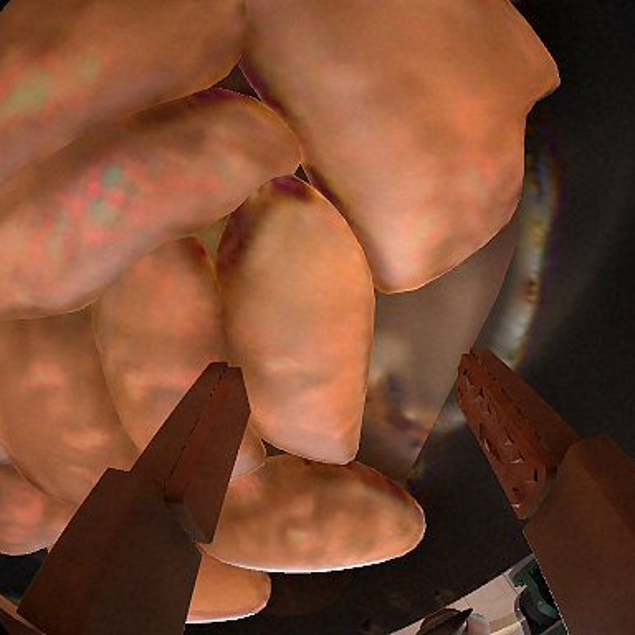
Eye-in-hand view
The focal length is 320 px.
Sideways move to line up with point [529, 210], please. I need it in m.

right: 0.04

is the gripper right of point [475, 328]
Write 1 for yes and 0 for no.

0

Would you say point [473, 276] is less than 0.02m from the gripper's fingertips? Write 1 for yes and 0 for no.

0

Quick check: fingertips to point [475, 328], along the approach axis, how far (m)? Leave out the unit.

0.02

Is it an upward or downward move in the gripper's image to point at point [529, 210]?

up

